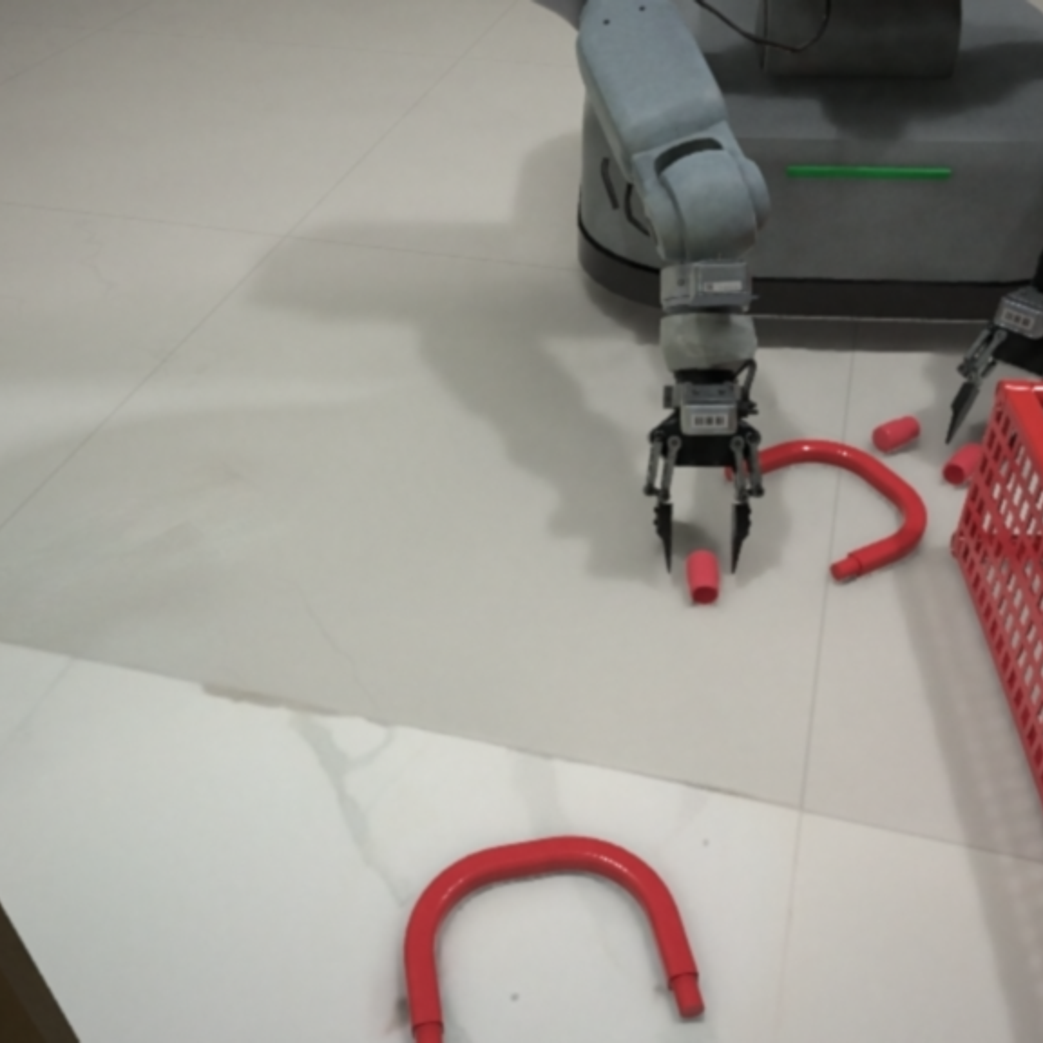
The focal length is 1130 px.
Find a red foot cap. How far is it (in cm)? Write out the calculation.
Position in the image: (701, 562)
Edge pixels: (702, 550), (702, 604)
Size in the image = 604 − 550 = 54 px
True size ≈ 4.6 cm
Distance = focal length × true size / size in the image = 1130 × 4.6 / 54 = 96.3 cm
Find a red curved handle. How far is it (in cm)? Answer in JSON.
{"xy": [419, 924], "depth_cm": 70.8}
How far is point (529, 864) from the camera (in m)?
0.743
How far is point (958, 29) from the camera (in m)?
1.149
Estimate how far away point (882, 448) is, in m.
1.104
